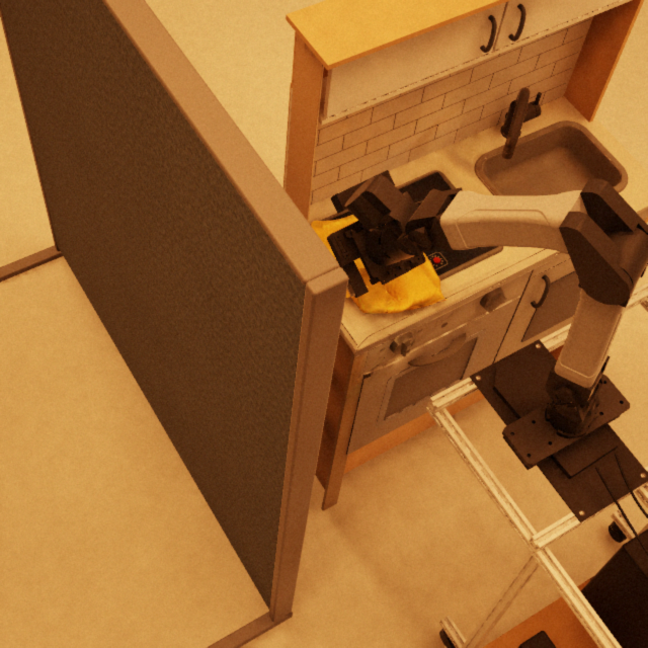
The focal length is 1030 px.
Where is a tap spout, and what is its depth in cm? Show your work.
Position in the image: (510, 140)
Edge pixels: (506, 158), (525, 87)
Apparent span = sqrt((525 - 506)^2 + (158 - 87)^2) = 73 px
True span ≈ 12.7 cm
Depth = focal length * true span / apparent span = 1030 * 12.7 / 73 = 179.2 cm
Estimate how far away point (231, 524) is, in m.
1.978
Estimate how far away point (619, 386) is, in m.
2.388
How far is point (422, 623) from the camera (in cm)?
205.6
